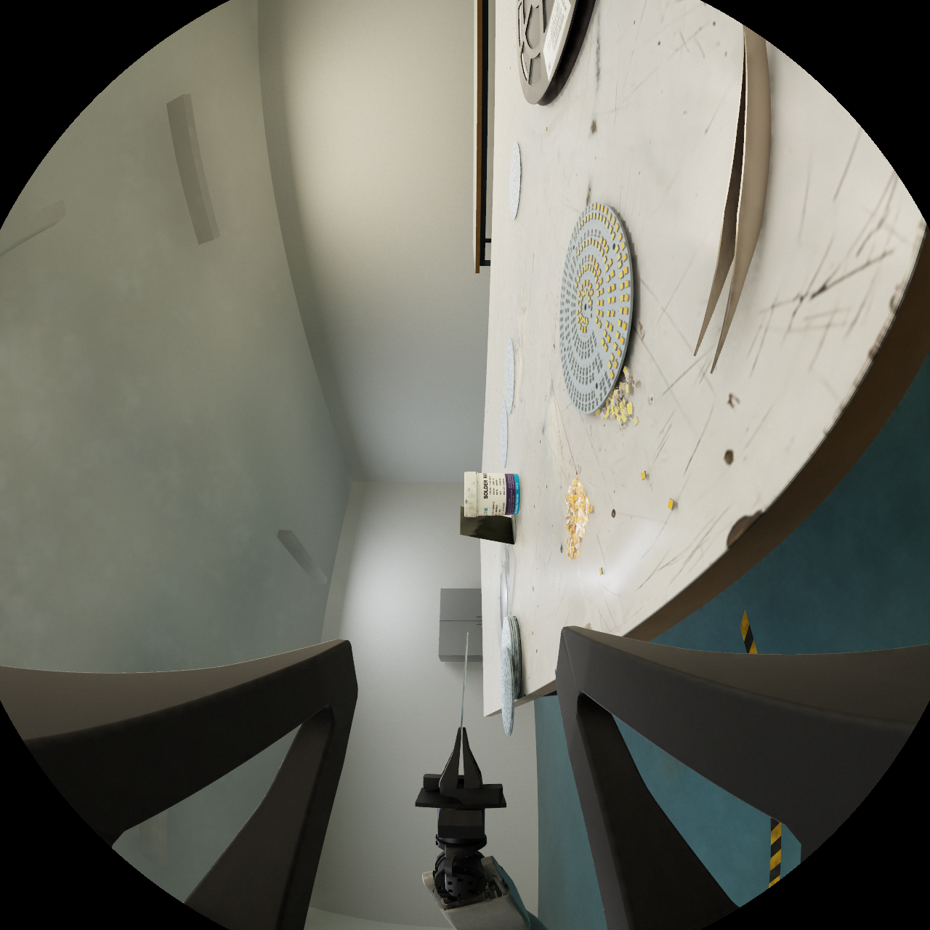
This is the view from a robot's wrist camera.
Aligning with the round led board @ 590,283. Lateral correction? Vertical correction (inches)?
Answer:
right: 2.8 inches / up: 5.2 inches
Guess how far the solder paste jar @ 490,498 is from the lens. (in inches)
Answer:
18.2 inches
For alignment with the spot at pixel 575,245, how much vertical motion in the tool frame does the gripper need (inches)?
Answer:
up: 6.8 inches
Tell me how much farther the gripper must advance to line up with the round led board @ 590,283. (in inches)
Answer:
4.8 inches
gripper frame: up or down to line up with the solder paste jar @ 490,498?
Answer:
down
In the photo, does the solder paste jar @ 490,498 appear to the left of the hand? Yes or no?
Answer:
no
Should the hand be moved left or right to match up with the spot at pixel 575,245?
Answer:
right
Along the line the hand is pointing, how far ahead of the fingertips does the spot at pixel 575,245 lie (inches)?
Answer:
5.7 inches
